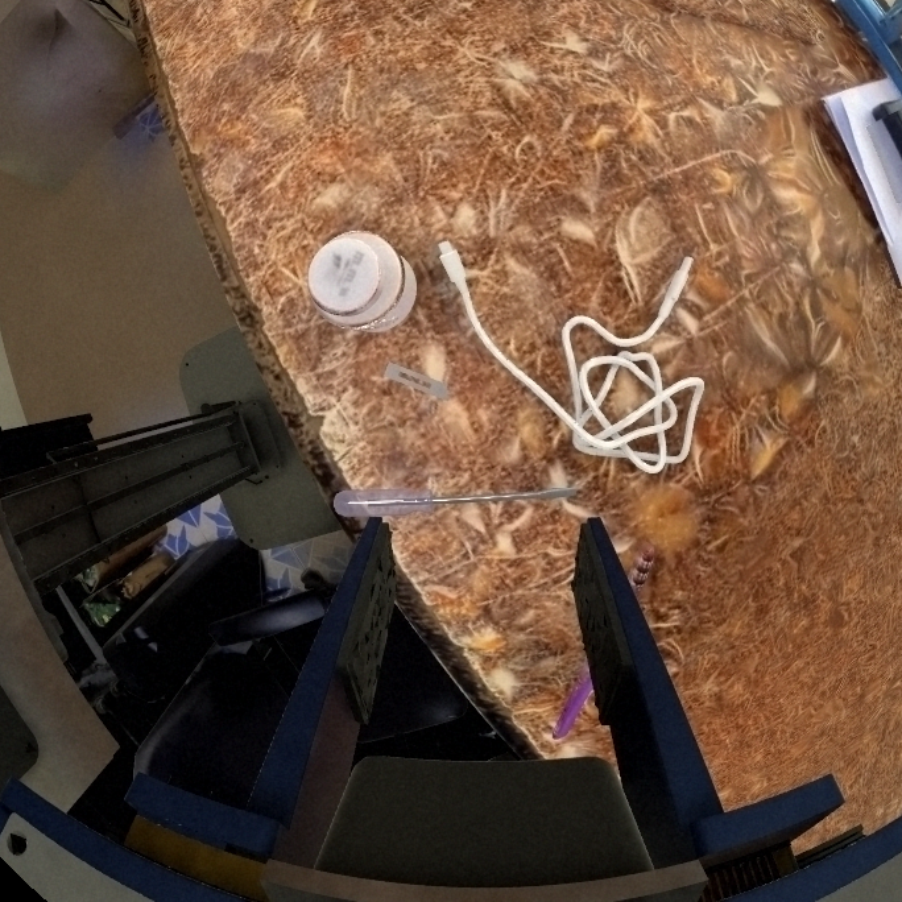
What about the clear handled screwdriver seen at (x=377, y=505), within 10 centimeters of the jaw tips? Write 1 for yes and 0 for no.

0

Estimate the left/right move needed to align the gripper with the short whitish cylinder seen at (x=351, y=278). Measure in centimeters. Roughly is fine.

left: 7

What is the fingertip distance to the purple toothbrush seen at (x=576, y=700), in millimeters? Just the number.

251

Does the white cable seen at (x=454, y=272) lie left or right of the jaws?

left

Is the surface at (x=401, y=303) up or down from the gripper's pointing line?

up

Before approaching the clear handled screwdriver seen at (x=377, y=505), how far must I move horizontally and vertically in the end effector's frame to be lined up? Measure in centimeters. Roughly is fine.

left: 6, down: 7

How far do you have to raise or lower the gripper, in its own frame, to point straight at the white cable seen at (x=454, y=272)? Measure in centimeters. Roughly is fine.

up: 7

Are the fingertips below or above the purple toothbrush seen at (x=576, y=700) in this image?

above

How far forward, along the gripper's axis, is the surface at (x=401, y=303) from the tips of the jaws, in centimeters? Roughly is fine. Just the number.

17

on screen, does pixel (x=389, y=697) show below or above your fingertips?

below

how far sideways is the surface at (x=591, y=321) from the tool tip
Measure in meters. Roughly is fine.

right: 0.06

